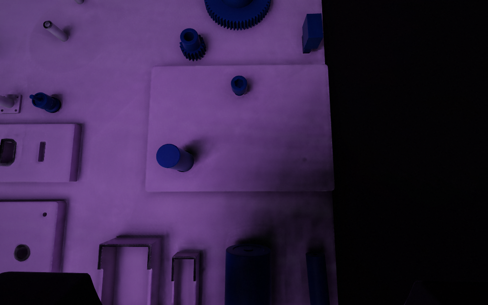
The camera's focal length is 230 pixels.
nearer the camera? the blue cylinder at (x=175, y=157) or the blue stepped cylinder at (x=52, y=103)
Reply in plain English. The closer one is the blue cylinder.
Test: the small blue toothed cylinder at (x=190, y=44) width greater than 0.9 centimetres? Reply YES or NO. YES.
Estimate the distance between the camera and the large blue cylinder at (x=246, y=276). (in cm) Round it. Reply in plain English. Approximately 15 centimetres.
